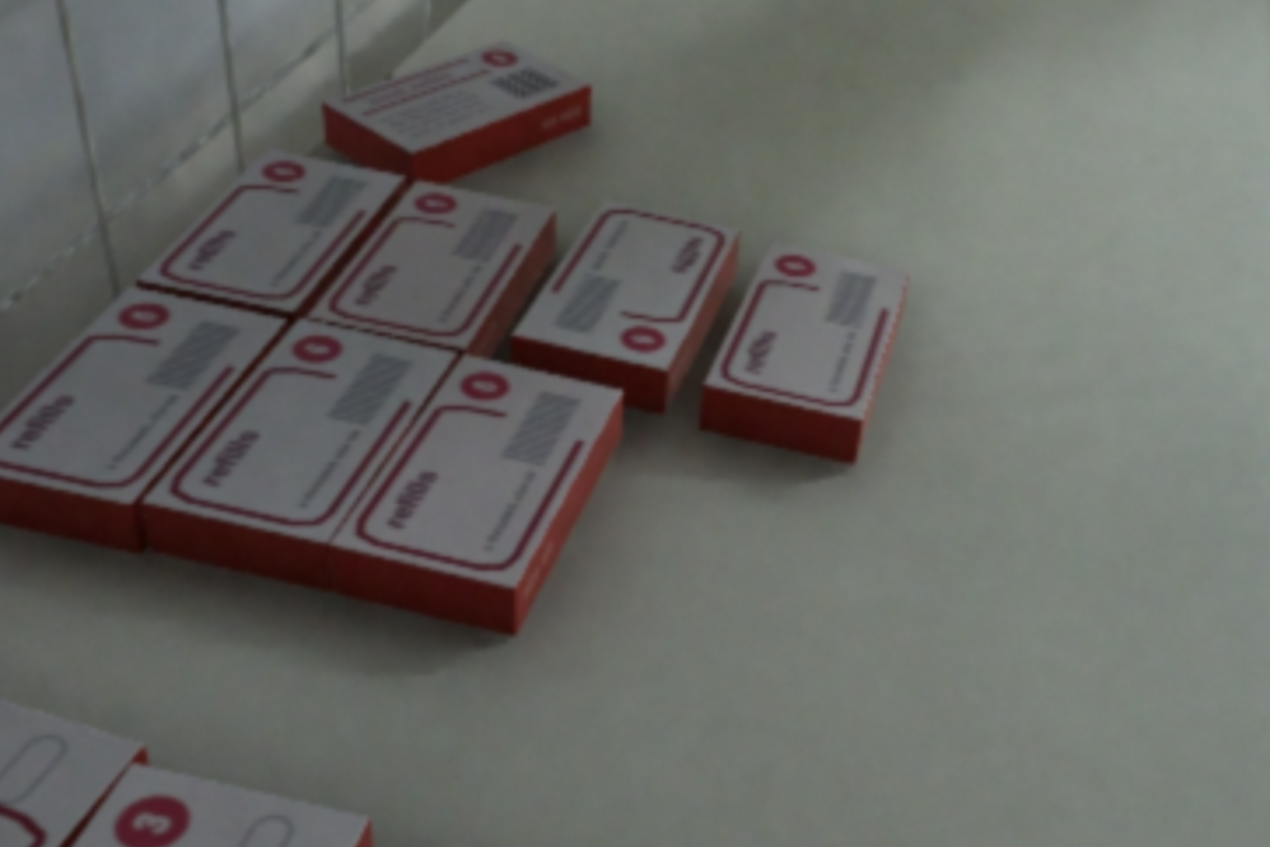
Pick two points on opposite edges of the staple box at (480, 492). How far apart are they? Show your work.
Physical size ≈ 3.9 cm
Opposite edges: (395, 448), (566, 538)
Apparent size = √((566 - 395)² + (538 - 448)²) = 193 px
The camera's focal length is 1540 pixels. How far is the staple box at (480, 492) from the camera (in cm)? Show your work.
Distance = focal length × physical size / apparent size = 1540 × 3.9 / 193 = 31.1 cm
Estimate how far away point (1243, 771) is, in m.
0.291
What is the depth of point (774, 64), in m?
0.500
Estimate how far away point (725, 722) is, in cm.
28.3
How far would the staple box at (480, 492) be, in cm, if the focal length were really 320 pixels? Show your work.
Distance = focal length × physical size / apparent size = 320 × 3.9 / 193 = 6.5 cm
